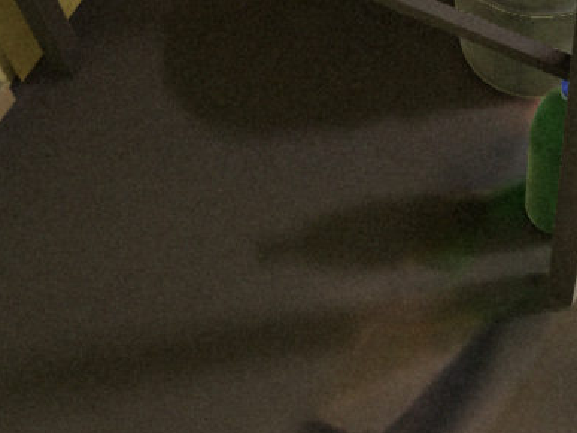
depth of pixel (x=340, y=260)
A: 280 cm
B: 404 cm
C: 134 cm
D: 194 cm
D: 194 cm

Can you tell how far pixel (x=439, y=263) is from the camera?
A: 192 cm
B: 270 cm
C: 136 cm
A: 192 cm

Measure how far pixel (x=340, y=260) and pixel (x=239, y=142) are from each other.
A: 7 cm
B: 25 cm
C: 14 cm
B: 25 cm

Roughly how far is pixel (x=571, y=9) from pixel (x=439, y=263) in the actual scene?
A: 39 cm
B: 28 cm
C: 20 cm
A: 39 cm

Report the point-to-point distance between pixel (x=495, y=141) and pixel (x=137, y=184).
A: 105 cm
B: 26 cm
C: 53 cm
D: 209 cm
C: 53 cm

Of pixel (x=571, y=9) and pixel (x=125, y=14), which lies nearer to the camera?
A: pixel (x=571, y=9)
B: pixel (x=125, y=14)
A: pixel (x=571, y=9)

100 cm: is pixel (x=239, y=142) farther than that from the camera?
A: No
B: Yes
B: Yes

